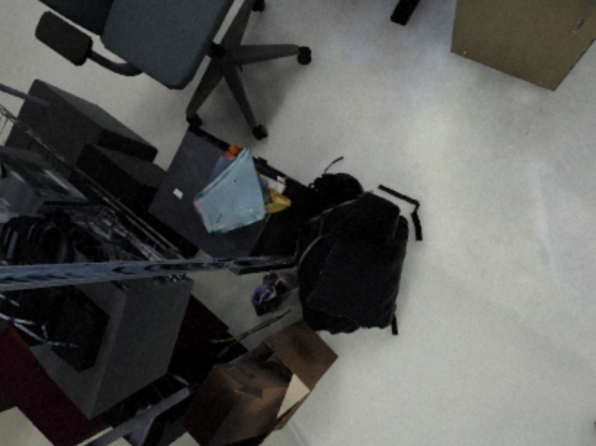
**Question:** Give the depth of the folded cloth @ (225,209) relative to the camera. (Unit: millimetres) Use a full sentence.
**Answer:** Seen from the camera, the folded cloth @ (225,209) lies at a depth of 873 millimeters.

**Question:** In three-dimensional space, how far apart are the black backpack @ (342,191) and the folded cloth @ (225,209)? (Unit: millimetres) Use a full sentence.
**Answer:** A straight line from the black backpack @ (342,191) to the folded cloth @ (225,209) would be 376 millimeters long.

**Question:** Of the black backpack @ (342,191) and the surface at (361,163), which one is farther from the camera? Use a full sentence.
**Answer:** When the surface at (361,163) and the black backpack @ (342,191) are compared by camera distance, the farther is the surface at (361,163).

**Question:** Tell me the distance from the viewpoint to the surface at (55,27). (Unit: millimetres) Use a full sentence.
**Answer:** The estimated depth of the surface at (55,27) from the camera is 1001 millimeters.

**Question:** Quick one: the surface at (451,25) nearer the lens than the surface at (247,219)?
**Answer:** Nope.

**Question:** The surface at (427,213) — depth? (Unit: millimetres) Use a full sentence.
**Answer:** As far as I can tell, the surface at (427,213) is 1165 millimeters from the camera.

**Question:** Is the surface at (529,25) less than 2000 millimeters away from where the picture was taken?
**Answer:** Yep.

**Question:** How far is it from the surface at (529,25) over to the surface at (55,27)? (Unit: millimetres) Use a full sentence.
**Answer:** Between the surface at (529,25) and the surface at (55,27), the distance is 1381 millimeters.

